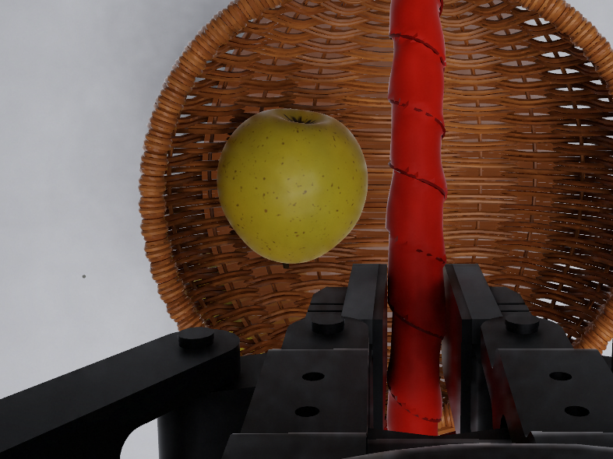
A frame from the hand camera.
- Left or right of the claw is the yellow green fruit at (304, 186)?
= left
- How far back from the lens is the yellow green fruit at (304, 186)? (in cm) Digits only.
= 30.7
